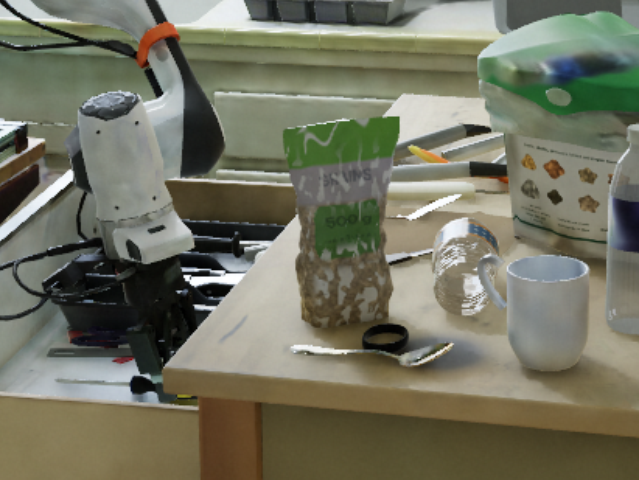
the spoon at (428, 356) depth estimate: 2.34 meters.
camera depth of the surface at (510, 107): 2.62 meters.
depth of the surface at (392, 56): 3.68 meters.
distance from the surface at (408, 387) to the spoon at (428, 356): 0.07 meters.
